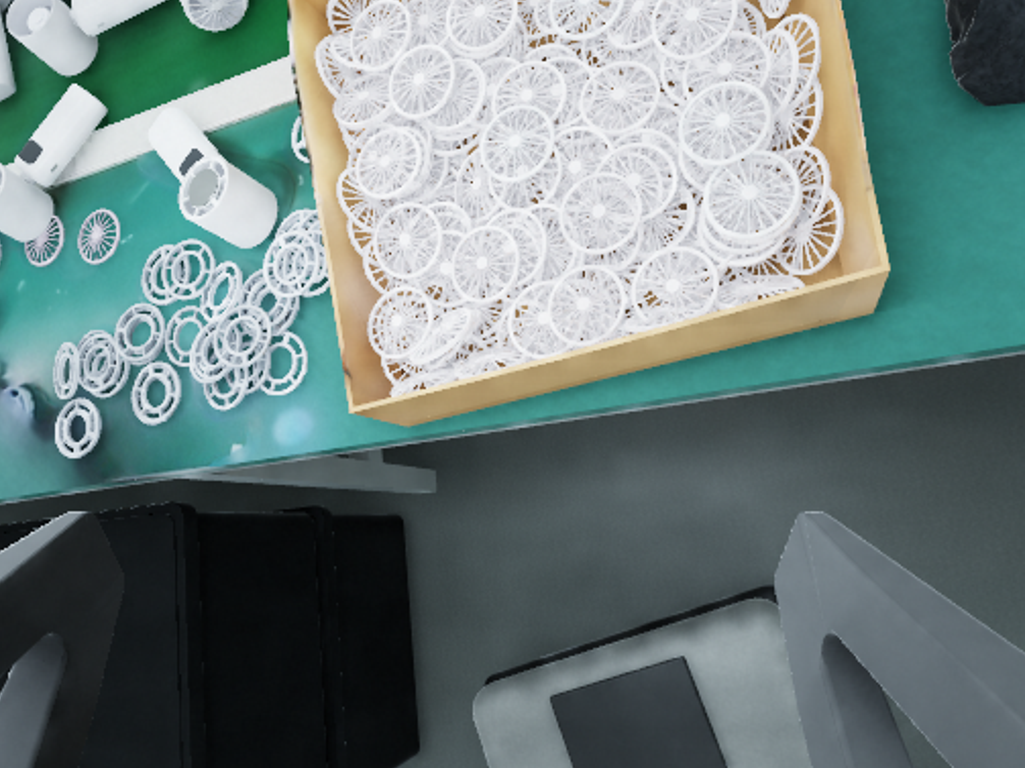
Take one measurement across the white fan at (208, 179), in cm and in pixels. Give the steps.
Actual span ~ 5.5 cm
Opposite edges: (181, 210), (226, 160)
Span in pixels = sqrt((226 - 181)**2 + (210 - 160)**2) = 67 px
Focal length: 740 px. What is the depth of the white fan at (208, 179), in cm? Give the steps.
Distance from the camera = focal length * actual span / span in pixels = 740 * 5.5 / 67 = 60.7 cm
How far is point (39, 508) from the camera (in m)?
1.748
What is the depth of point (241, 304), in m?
0.608
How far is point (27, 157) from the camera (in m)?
0.693
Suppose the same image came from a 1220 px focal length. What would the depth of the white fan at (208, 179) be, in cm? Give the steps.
Distance from the camera = focal length * actual span / span in pixels = 1220 * 5.5 / 67 = 100.1 cm
